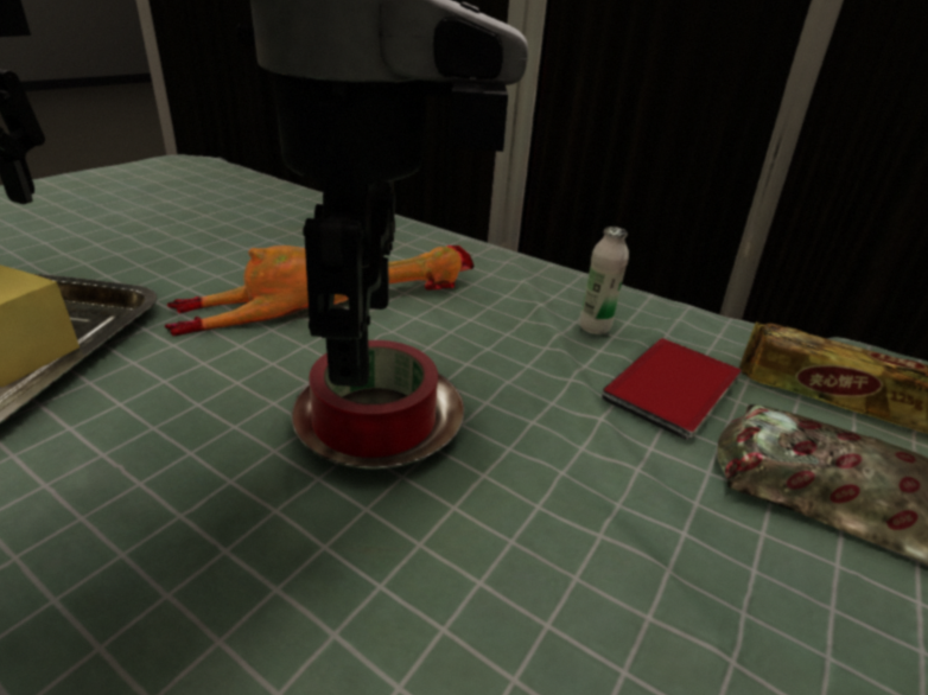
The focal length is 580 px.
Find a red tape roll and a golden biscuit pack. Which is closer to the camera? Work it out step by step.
Red tape roll: pixel (398, 419), depth ≈ 42.9 cm
Golden biscuit pack: pixel (915, 402), depth ≈ 51.6 cm
Compare the depths: 42.9 < 51.6
Closer: red tape roll
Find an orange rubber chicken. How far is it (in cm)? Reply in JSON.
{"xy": [268, 281], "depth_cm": 58.6}
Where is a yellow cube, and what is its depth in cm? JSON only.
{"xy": [4, 329], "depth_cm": 47.3}
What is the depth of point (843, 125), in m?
0.879
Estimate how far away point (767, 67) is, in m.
0.931
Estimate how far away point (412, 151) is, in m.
0.296
